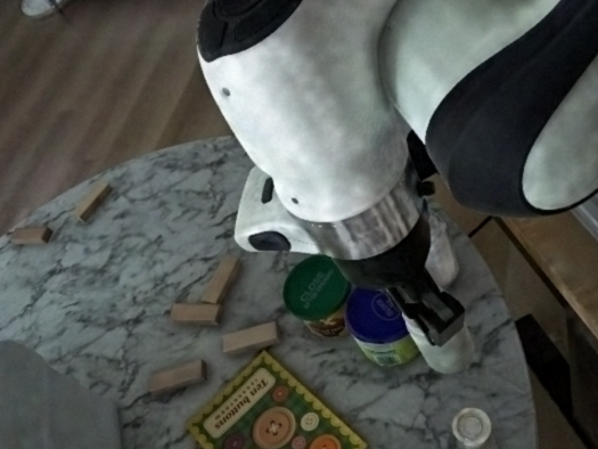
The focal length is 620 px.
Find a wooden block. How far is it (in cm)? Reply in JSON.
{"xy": [216, 290], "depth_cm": 86.0}
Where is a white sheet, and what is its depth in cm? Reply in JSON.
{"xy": [58, 437], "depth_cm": 67.5}
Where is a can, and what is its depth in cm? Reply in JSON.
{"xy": [408, 353], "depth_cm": 71.1}
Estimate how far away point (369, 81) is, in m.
0.32
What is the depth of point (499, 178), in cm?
26.7
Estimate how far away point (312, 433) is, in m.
0.70
